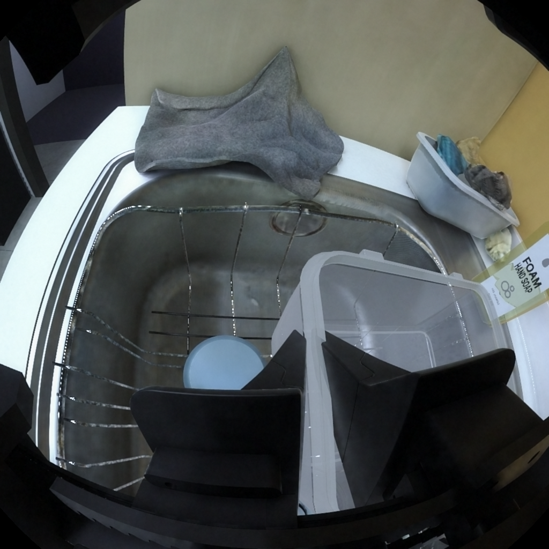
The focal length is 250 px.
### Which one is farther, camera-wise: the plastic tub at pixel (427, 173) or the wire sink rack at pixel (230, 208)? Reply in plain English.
The plastic tub is further.

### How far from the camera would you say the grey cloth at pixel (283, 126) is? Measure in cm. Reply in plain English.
About 23.8 cm.

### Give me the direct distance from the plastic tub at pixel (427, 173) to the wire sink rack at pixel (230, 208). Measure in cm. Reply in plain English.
Around 24.9 cm, point to point.

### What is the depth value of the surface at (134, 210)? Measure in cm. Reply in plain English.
Somewhere near 17.7 cm.

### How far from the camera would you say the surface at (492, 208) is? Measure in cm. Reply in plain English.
Its depth is about 22.2 cm.

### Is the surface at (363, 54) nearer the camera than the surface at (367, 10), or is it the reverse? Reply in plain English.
The surface at (367, 10) is closest.

